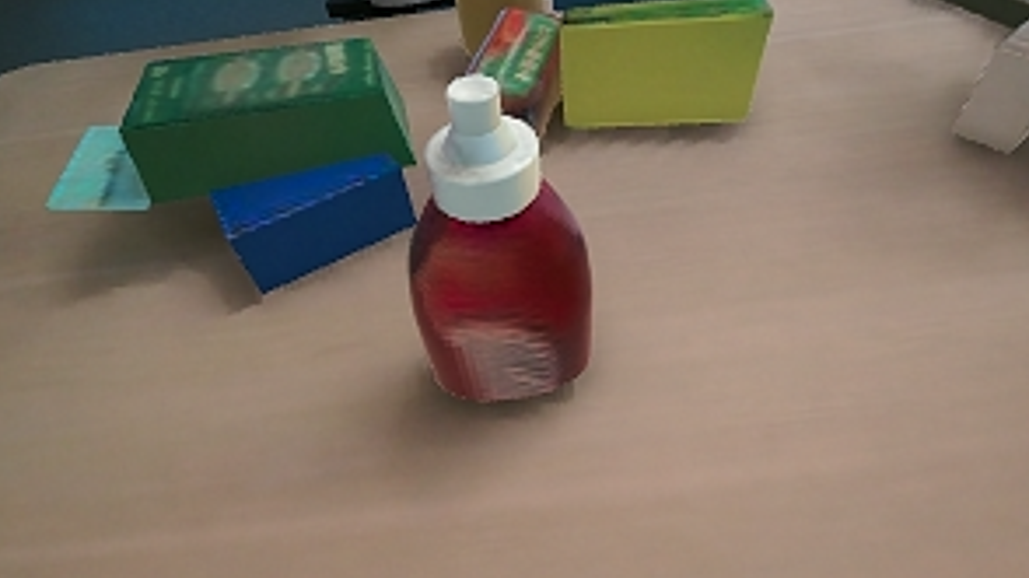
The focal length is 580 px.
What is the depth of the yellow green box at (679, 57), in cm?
38.8
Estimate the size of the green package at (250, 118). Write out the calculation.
Real size ~ 21.1 cm
Endpoints: (77, 146), (401, 94)
Apparent size = sqrt((401 - 77)**2 + (146 - 94)**2) = 328 px
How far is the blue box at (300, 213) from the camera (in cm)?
32.3
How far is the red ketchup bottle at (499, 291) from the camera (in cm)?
24.2
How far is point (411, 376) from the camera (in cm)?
30.2
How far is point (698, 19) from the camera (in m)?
0.37
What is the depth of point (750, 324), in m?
0.31
